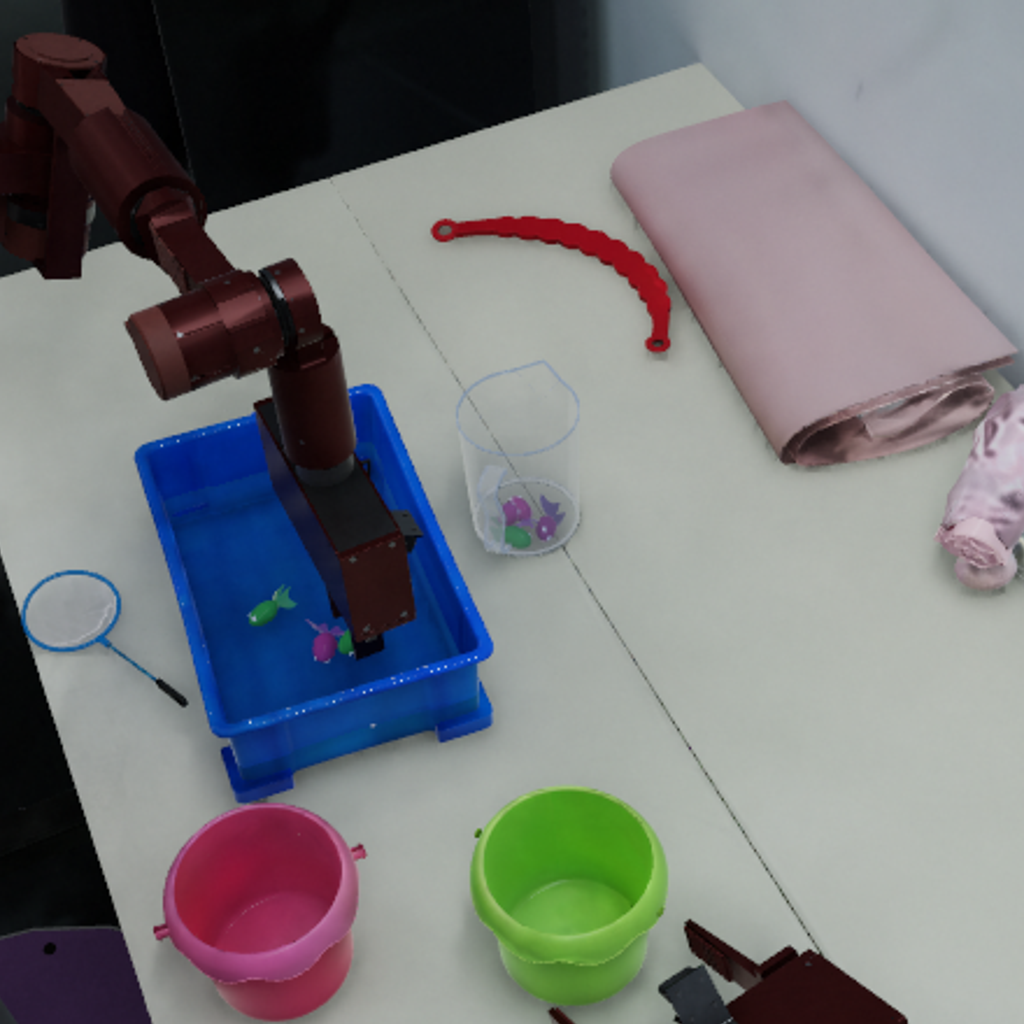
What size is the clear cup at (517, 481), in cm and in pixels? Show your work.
True size ≈ 14.5 cm
Edge pixels: (517, 367), (517, 556)
Size in the image = 556 - 367 = 189 px
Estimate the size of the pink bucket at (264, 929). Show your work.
True size ≈ 13.1 cm
Edge pixels: (237, 1010), (286, 805)
Size in the image = √((286 - 237)² + (1010 - 805)²) = 211 px
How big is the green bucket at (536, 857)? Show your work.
True size ≈ 13.5 cm
Edge pixels: (523, 794), (626, 984)
Size in the image = √((626 - 523)² + (984 - 794)²) = 216 px
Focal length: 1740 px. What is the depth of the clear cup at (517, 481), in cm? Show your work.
Distance = focal length · true size / size in the image = 1740 · 14.5 / 189 = 133.5 cm
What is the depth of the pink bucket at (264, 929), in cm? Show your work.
Distance = focal length · true size / size in the image = 1740 · 13.1 / 211 = 108.0 cm
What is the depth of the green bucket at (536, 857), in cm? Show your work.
Distance = focal length · true size / size in the image = 1740 · 13.5 / 216 = 108.8 cm
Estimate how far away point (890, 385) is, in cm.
138.9
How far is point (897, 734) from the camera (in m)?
1.22
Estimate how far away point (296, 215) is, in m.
1.66
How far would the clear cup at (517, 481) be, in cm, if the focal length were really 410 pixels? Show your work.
Distance = focal length · true size / size in the image = 410 · 14.5 / 189 = 31.5 cm
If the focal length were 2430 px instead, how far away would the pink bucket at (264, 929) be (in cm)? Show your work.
Distance = focal length · true size / size in the image = 2430 · 13.1 / 211 = 150.9 cm
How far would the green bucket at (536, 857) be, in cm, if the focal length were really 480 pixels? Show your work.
Distance = focal length · true size / size in the image = 480 · 13.5 / 216 = 30.0 cm
